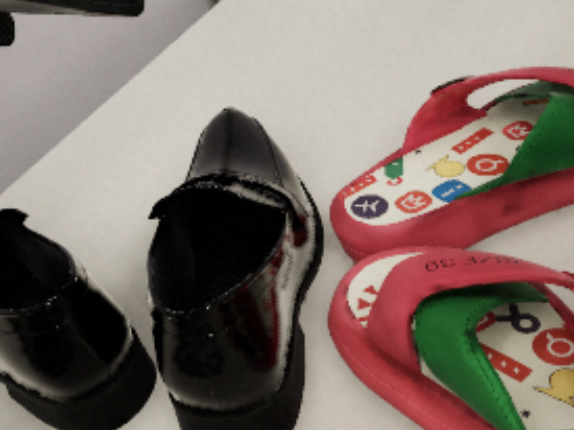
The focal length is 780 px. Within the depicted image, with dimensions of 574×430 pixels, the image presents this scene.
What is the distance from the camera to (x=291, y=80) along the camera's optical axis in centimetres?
75.2

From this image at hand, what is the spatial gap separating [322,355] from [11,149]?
439 millimetres

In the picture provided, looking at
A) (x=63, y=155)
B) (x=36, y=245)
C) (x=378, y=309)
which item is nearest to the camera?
(x=378, y=309)

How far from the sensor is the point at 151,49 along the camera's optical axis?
3.029ft

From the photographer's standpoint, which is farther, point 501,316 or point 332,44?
point 332,44

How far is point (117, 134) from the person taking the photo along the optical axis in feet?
2.417

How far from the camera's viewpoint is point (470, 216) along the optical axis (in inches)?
20.58

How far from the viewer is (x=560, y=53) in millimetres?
700

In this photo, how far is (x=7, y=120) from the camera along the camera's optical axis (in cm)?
76.0

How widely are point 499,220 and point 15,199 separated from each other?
0.412 m

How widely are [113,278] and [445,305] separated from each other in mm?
279

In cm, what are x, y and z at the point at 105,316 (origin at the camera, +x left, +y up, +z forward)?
(10.5, -5.8, 44.2)

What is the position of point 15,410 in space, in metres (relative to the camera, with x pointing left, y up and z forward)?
(0.178, -0.128, 0.497)

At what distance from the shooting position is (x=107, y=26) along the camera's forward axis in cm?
85.4

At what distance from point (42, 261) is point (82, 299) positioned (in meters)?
0.124

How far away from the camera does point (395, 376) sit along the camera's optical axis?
43.0 cm

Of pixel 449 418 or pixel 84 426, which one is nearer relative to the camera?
pixel 449 418
